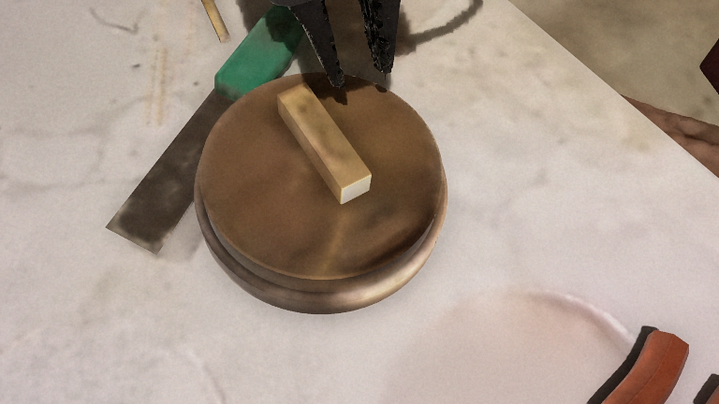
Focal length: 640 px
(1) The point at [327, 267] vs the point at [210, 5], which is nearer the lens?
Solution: the point at [327, 267]
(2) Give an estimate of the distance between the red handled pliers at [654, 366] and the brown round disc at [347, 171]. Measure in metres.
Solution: roughly 0.148 metres
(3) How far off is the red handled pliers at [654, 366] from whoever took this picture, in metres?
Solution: roughly 0.259 metres
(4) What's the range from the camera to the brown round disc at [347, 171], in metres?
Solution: roughly 0.265 metres
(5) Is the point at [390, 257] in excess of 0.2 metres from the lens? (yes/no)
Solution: yes
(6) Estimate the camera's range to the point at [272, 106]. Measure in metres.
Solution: roughly 0.296 metres
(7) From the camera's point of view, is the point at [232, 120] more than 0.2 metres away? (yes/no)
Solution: yes
